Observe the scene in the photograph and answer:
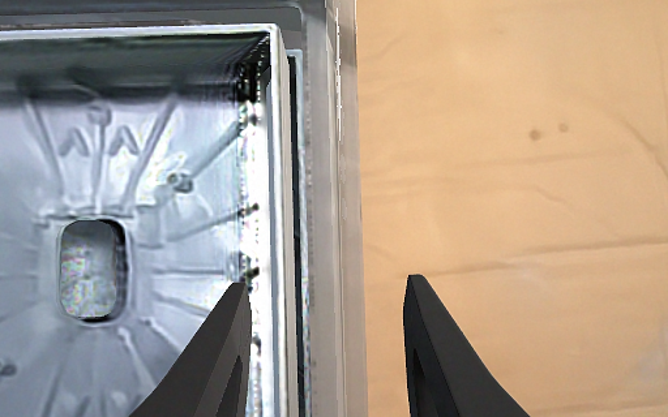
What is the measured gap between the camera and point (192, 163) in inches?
6.19

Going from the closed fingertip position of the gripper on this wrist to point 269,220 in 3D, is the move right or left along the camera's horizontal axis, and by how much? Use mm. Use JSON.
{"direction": "left", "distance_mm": 19}

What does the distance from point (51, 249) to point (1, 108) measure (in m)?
0.047

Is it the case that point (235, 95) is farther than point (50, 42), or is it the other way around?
point (235, 95)

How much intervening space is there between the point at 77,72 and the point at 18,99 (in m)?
0.022

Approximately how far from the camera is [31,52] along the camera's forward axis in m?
0.141

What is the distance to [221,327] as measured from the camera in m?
0.091

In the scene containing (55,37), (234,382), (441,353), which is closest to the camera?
(441,353)

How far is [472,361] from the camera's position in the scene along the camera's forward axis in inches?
3.07

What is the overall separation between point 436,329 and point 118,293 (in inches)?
4.36

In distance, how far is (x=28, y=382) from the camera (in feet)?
0.505

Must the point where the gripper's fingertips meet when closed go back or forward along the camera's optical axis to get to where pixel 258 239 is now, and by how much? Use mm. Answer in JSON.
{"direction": "forward", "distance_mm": 44}

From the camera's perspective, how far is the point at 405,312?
0.110 metres

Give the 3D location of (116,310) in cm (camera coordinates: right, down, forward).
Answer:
(-6.8, 3.2, 15.6)

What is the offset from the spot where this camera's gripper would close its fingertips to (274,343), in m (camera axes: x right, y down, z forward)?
(-0.017, 0.022, 0.042)

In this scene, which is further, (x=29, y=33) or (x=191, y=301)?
(x=191, y=301)

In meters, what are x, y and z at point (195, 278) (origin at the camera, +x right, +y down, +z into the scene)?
(-0.044, 0.022, 0.156)

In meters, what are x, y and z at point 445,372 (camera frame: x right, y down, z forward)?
(0.017, 0.025, 0.076)

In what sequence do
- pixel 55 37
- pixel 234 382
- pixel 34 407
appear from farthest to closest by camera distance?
pixel 34 407 → pixel 55 37 → pixel 234 382

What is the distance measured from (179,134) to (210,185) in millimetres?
19

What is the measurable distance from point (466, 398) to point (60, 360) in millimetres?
135

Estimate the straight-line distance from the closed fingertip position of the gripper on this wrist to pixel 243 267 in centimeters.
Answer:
5.1

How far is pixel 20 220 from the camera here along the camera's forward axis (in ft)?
0.514

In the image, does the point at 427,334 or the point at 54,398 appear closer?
the point at 427,334

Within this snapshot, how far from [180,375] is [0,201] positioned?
0.380 ft

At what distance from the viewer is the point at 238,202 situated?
15.6 centimetres

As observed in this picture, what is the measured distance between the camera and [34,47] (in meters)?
0.138
